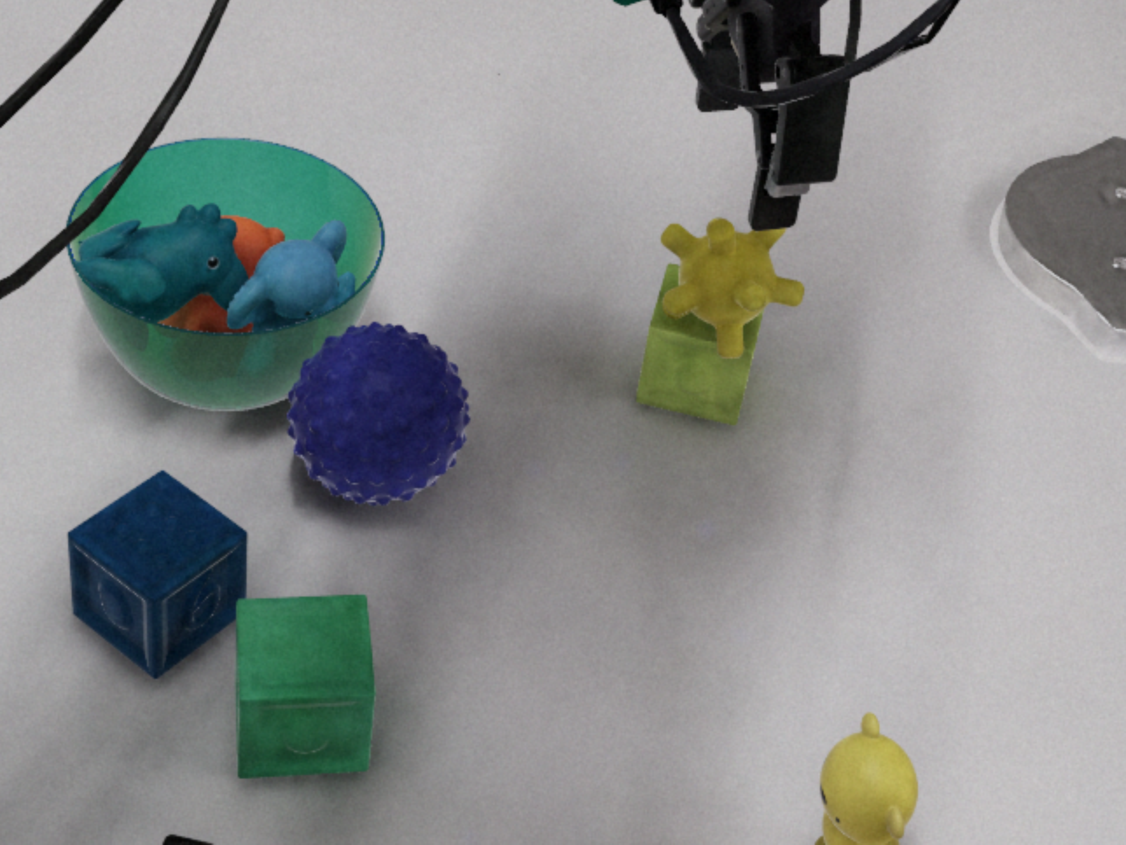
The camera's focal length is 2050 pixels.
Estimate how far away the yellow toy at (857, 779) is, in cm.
82.4
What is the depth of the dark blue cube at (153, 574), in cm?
94.3
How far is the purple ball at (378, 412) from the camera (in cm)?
95.7
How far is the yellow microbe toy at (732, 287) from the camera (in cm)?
104.8
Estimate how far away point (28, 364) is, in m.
1.024
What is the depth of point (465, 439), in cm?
98.1
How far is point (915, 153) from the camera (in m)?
1.272
